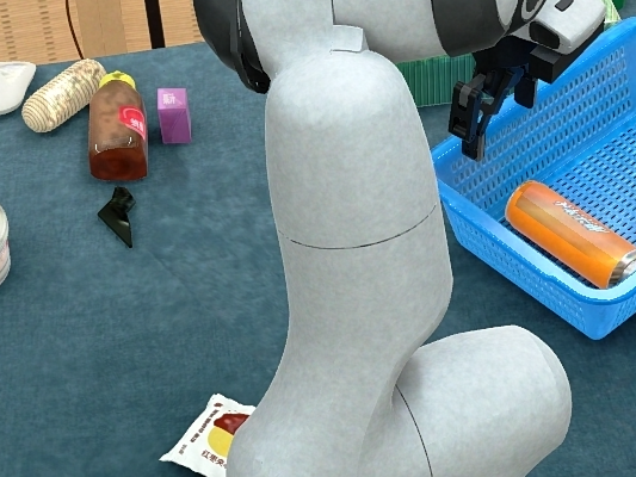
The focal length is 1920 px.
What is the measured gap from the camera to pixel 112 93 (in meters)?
2.095

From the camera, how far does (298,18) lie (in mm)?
1230

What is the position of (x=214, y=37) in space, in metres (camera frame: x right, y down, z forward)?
(-0.068, -0.132, 1.260)

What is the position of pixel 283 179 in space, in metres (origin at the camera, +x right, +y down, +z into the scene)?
(-0.022, -0.038, 1.219)

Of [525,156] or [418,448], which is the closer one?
[418,448]

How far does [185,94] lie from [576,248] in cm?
47.2

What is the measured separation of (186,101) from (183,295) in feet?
0.818

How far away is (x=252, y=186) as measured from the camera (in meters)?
2.051

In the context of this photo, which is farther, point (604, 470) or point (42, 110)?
point (42, 110)

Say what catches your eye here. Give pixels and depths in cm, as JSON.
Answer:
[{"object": "orange soda can", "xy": [616, 256], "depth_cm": 187.1}, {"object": "reddish brown bottle", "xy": [127, 111], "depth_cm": 207.3}, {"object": "purple box", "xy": [173, 104], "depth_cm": 207.2}]

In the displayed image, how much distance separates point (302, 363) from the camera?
1288 millimetres

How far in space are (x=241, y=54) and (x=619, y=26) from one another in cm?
86.6

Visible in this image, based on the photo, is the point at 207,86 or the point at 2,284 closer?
the point at 2,284

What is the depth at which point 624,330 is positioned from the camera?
1878 millimetres

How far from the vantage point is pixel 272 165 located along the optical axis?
4.023 ft

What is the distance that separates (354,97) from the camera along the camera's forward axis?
3.896 feet

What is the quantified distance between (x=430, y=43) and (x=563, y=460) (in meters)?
0.652

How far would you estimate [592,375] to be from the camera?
1.842 meters
